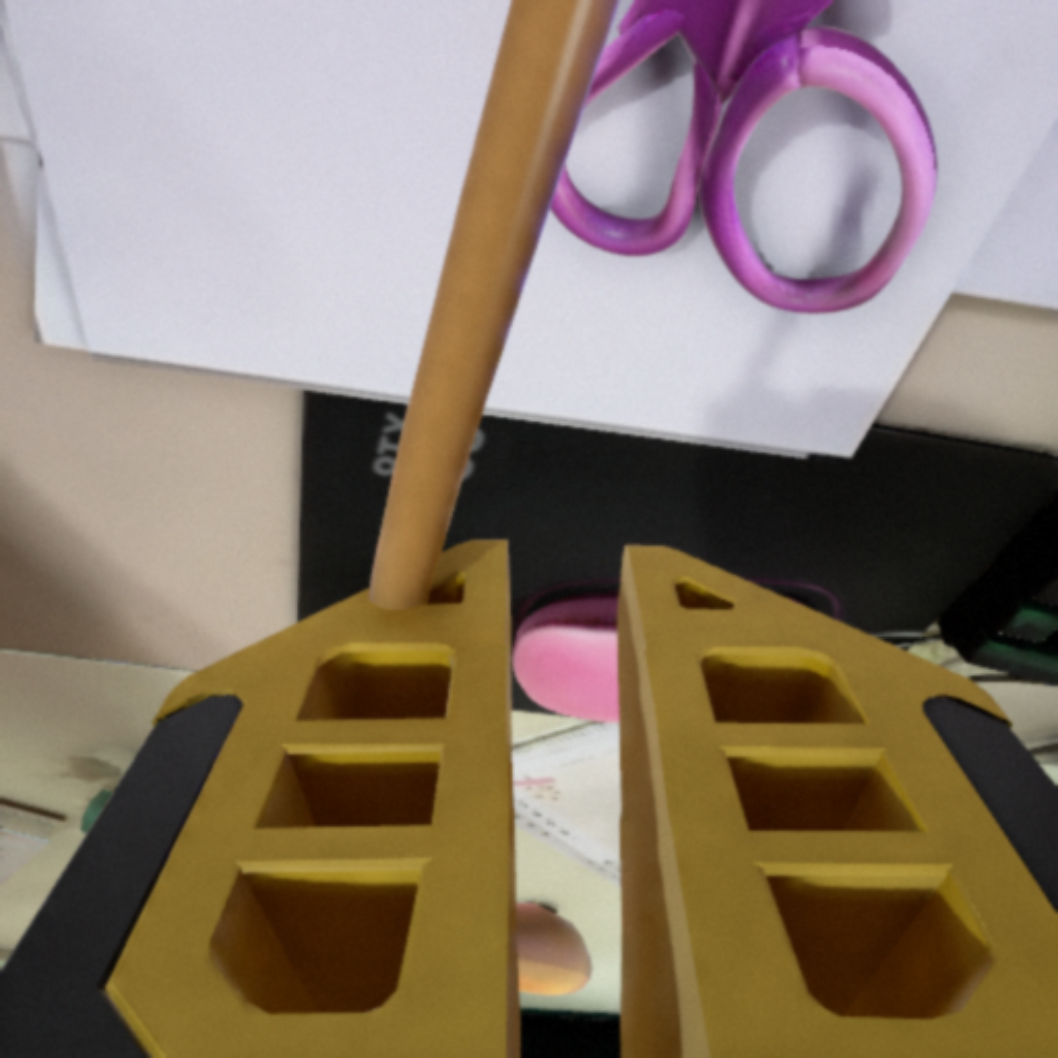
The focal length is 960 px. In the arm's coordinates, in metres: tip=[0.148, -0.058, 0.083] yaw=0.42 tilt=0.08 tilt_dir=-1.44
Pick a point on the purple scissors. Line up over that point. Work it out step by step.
Purple scissors: pixel (740, 40)
Where the gripper would land: (563, 40)
Gap right in the picture ≈ 0.029 m
Gap up in the picture ≈ 0.012 m
Picture right, in the arm's axes = (cos(yaw), sin(yaw)) = (cos(0.42), sin(0.42)) = (0.913, 0.408)
Picture up, in the arm's axes = (-sin(yaw), cos(yaw)) = (-0.408, 0.913)
Move = gap right · picture right + gap up · picture up = 0.029 · (0.913, 0.408) + 0.012 · (-0.408, 0.913) = (0.022, 0.023) m
New position = tip + move = (0.148, -0.058) + (0.022, 0.023) = (0.170, -0.035) m
Length of the move = √(0.022² + 0.023²) = 0.032 m
Lined up before moving (within 0.02 m)? 0.032 ≥ 0.02, so no
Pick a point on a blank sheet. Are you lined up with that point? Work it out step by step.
Blank sheet: pixel (67, 327)
Where the gripper would land: (563, 40)
Gap right in the picture ≈ -0.127 m
Gap up in the picture ≈ -0.074 m
Picture right, in the arm's axes = (cos(yaw), sin(yaw)) = (cos(0.42), sin(0.42)) = (0.913, 0.408)
Picture up, in the arm's axes = (-sin(yaw), cos(yaw)) = (-0.408, 0.913)
Move = gap right · picture right + gap up · picture up = -0.127 · (0.913, 0.408) + (-0.074) · (-0.408, 0.913) = (-0.086, -0.119) m
New position = tip + move = (0.148, -0.058) + (-0.086, -0.119) = (0.062, -0.177) m
Length of the move = √((-0.086)² + (-0.119)²) = 0.147 m
Lined up (within 0.02 m)? 0.147 ≥ 0.02, so no
